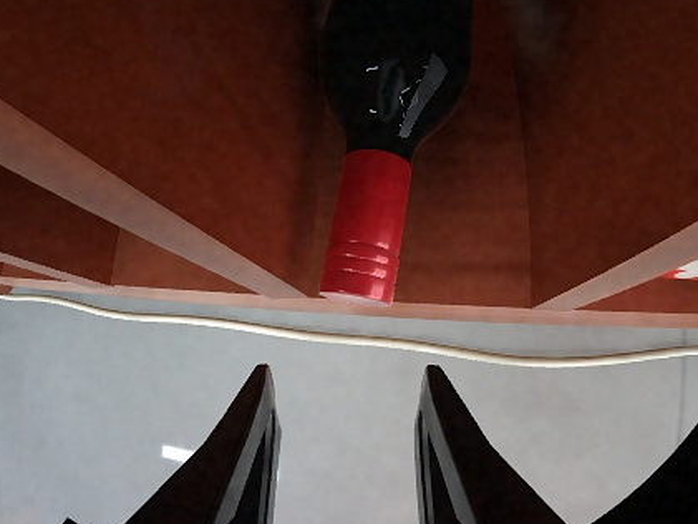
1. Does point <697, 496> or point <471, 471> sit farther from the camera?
point <471, 471>
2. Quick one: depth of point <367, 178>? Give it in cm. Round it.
15
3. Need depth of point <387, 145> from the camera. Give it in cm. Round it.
15
